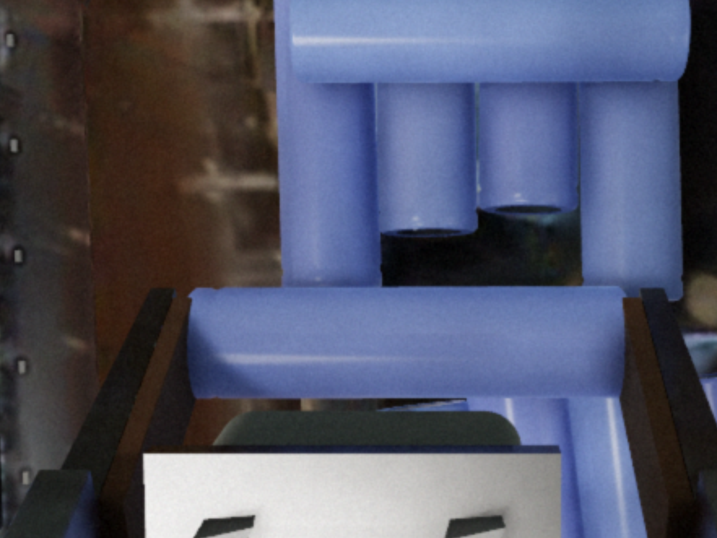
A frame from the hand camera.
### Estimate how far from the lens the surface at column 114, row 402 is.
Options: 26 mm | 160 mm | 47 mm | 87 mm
160 mm

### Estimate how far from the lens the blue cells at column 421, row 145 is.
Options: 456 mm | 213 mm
213 mm

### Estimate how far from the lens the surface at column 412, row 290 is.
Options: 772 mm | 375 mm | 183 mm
183 mm

